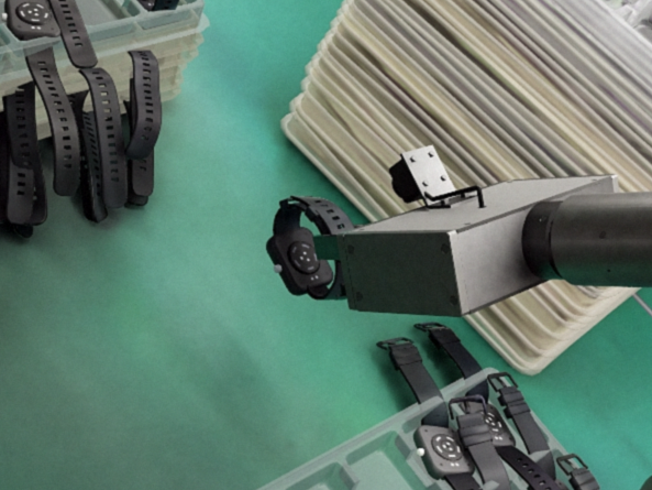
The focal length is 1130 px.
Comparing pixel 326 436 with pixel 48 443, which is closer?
pixel 48 443

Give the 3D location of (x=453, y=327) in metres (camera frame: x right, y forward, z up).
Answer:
(0.103, 0.918, -0.067)

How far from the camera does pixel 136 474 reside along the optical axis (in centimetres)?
72.2

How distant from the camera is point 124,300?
808 mm

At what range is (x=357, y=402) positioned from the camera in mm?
829

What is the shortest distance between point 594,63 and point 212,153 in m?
0.33

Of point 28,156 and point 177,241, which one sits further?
point 177,241

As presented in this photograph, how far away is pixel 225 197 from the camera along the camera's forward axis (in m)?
0.91

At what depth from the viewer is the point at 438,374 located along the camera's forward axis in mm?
878

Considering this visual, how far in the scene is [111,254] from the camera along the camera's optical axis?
0.83 meters

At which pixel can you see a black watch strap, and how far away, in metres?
(529, 436), 0.839 metres

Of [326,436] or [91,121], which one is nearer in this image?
[326,436]

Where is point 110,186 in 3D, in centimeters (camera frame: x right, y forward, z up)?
(-15.9, 84.0, 4.3)

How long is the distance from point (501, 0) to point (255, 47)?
315mm

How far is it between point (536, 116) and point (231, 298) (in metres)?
0.26

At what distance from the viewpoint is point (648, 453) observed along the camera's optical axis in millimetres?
911

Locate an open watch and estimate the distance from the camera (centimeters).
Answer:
(441, 439), 81.9 centimeters

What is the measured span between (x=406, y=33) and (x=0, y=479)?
1.435ft

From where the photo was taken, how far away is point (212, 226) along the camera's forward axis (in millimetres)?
888
